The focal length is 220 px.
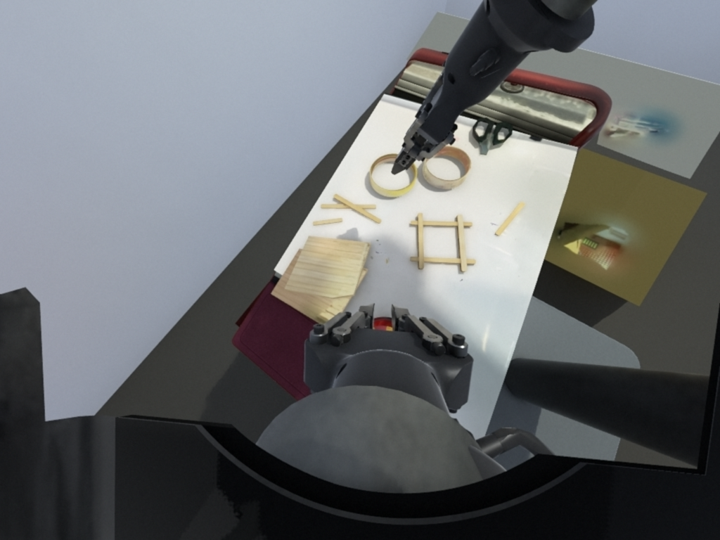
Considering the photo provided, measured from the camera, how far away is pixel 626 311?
3.211 feet

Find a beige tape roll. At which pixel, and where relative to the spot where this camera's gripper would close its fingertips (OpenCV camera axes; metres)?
[450,150], offset (0.162, -0.288, 0.212)

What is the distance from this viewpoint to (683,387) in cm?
31.0

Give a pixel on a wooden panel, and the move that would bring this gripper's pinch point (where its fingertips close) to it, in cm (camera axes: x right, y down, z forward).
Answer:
[319, 260], offset (-9.7, -5.7, 14.7)

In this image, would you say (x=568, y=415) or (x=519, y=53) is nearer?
(x=519, y=53)

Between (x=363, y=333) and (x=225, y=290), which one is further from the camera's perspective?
(x=225, y=290)

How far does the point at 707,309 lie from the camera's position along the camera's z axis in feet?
3.15

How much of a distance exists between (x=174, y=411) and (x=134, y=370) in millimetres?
307

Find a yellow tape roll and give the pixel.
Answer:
(387, 156)

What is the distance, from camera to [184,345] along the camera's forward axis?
3.510 feet

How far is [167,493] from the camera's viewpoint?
0.01 m

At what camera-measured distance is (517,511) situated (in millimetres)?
11

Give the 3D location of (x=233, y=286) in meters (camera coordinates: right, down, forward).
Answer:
(-0.678, 0.088, 1.155)

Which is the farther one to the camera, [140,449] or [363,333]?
[363,333]

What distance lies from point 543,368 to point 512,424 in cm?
23.8

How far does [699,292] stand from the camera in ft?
3.23

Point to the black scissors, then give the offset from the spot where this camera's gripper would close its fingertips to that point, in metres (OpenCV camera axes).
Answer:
(484, 140), offset (0.237, -0.314, 0.221)

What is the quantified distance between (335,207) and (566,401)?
25.82 inches

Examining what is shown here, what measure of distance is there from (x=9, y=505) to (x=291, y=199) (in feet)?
4.70

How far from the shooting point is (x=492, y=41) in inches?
5.79

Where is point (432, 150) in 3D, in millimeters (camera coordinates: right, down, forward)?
(75, -125, 225)
